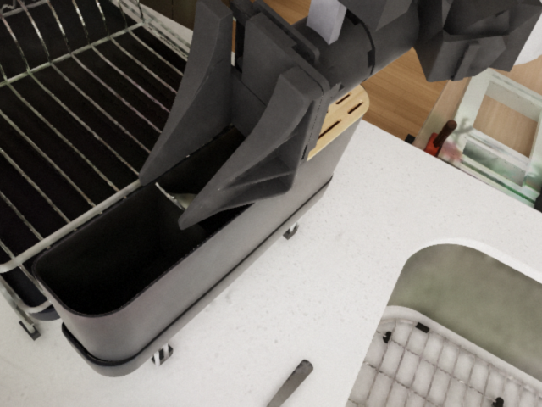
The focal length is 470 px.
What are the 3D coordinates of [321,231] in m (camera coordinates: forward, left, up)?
(0.552, -0.060, -0.034)

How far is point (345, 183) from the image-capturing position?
599 millimetres

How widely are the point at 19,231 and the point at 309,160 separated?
275 millimetres

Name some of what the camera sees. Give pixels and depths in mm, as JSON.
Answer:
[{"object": "fork", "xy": [182, 201], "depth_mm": 337}, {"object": "metal sink grid", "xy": [388, 336], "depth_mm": 721}, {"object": "spoon", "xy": [306, 368], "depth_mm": 457}]

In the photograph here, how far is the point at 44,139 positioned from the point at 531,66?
112.4cm

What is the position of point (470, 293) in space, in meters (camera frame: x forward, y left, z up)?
(0.666, -0.289, -0.131)

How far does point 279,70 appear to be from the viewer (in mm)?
256

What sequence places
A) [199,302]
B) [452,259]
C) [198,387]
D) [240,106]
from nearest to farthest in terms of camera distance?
[240,106] < [199,302] < [198,387] < [452,259]

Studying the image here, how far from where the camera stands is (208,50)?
0.267 meters

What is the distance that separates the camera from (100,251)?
330 millimetres

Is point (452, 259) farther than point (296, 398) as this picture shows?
Yes

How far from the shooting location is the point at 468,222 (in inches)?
23.54

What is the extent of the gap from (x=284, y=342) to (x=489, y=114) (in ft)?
2.558

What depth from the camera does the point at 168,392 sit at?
1.410 feet

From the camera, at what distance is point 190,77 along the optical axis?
0.281 metres

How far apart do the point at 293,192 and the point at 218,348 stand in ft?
0.582

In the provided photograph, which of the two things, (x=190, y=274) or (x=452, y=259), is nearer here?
(x=190, y=274)

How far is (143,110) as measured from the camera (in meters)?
0.542
